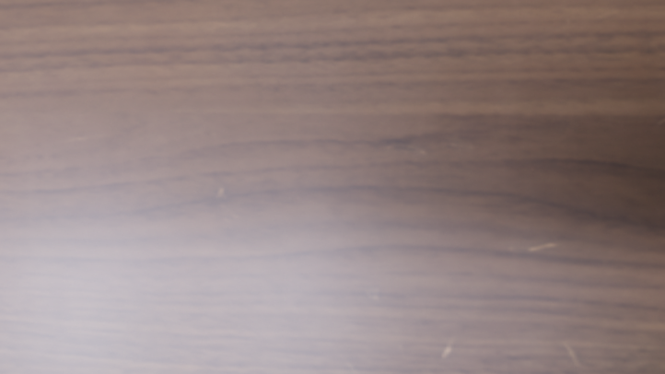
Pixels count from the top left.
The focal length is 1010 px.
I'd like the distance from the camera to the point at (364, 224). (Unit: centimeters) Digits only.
33.9

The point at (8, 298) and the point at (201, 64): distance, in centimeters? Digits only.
10.7

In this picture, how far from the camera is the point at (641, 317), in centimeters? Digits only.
32.8

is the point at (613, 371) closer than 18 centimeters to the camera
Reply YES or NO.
NO

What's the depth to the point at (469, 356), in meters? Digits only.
0.334

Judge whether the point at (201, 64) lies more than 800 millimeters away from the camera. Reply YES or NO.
NO

